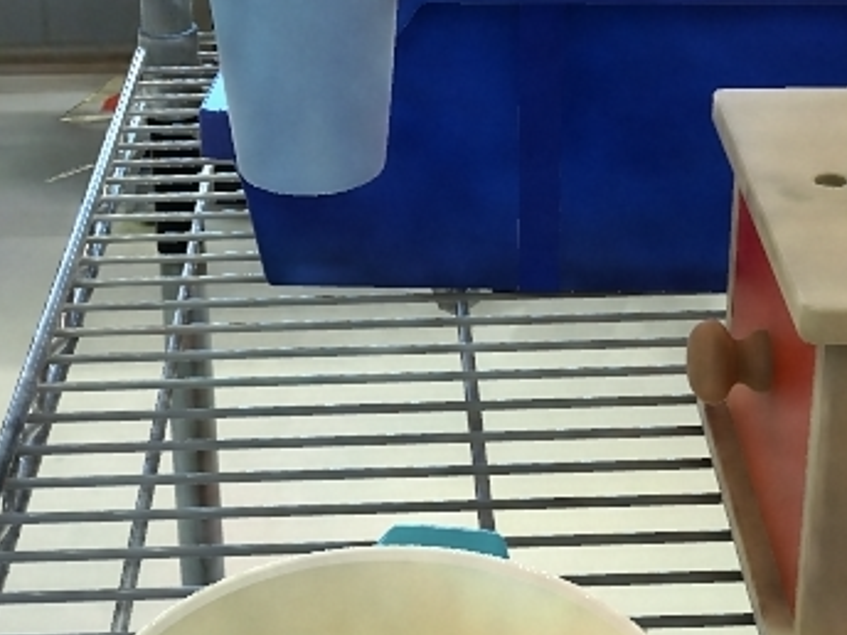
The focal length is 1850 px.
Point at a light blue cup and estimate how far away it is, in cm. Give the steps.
Position in the image: (306, 67)
Opposite edges: (214, 24), (396, 19)
Span in the image = √((396 - 214)² + (24 - 19)²) = 182 px
True span ≈ 4.2 cm
Depth = focal length × true span / span in the image = 1850 × 4.2 / 182 = 42.7 cm
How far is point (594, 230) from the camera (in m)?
0.666
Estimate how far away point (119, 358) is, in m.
0.645
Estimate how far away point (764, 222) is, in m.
0.477
